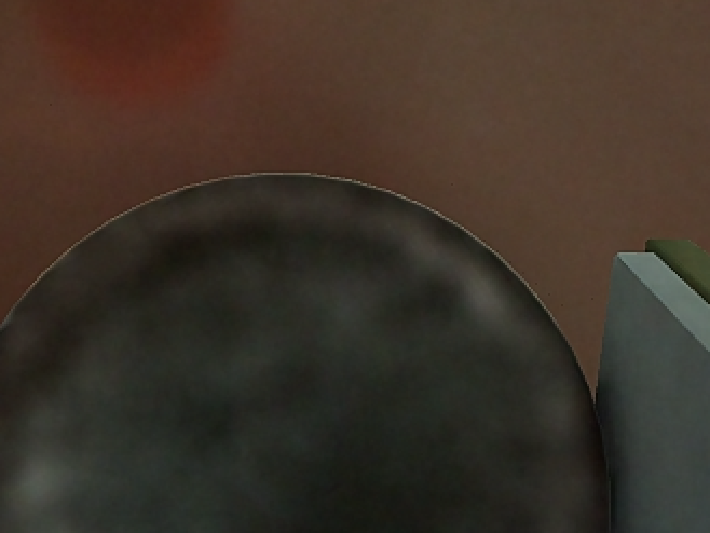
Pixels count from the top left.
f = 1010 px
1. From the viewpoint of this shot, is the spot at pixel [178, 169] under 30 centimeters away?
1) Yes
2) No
1
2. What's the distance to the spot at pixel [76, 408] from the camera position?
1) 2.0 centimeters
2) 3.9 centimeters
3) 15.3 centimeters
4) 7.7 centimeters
4
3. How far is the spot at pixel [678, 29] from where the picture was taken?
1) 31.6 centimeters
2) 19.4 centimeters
2
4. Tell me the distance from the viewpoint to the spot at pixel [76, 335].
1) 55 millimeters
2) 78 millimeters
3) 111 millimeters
2
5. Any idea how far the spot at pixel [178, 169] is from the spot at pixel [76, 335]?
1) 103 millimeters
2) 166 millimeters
1
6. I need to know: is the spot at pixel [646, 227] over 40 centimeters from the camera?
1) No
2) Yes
1
